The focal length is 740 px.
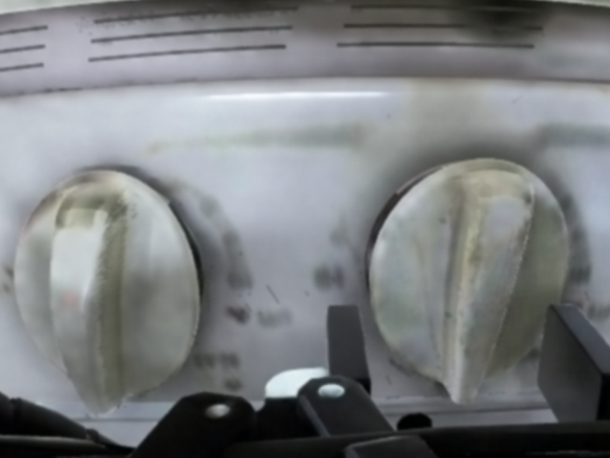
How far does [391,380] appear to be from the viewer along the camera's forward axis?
19.7 centimetres

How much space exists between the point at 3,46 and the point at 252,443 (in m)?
0.125

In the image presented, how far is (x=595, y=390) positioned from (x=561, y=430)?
46 mm

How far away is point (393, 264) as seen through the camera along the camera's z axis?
174 mm

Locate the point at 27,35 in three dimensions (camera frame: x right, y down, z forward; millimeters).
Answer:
(-70, -49, 174)

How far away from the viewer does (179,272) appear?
172mm

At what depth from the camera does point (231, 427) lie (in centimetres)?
10.9

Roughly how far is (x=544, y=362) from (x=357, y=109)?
0.073 metres

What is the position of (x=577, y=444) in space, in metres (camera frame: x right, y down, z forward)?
(0.036, 0.028, 0.089)

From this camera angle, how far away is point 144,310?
17.2cm

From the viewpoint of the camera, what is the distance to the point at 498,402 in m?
0.200

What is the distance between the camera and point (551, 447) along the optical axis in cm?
9.1

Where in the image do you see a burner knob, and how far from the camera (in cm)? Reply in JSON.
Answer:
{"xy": [454, 307], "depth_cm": 16.4}

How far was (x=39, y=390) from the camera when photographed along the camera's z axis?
0.651ft
